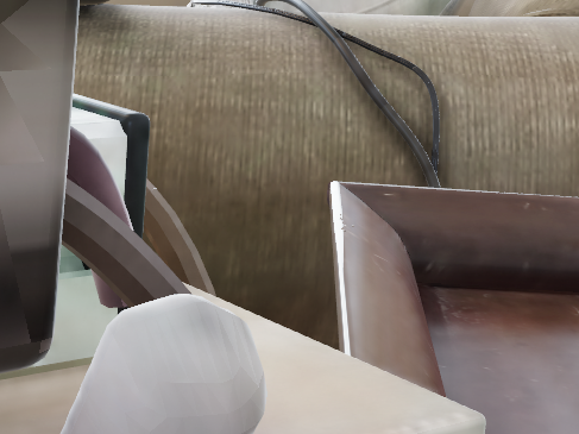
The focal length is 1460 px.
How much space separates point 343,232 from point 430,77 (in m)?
0.325

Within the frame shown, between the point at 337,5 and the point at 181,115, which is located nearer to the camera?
the point at 181,115

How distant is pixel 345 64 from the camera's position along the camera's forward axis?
2.599 feet

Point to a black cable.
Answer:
(370, 85)

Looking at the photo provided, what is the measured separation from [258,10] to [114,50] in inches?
3.85

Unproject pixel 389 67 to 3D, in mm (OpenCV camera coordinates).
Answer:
(54, -81, 793)

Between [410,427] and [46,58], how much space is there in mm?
109

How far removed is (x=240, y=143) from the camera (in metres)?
0.768

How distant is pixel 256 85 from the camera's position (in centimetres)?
78.0

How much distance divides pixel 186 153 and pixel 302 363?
54.0 cm

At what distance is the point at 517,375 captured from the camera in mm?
444

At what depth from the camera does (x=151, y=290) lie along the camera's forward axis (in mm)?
172

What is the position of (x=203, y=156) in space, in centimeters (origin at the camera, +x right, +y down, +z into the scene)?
(-4.5, -3.2, 76.7)

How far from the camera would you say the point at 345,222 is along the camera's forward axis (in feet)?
1.626

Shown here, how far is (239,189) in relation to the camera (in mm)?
765

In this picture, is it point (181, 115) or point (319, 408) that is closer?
point (319, 408)

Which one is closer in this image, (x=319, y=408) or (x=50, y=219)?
(x=50, y=219)

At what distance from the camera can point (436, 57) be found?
801mm
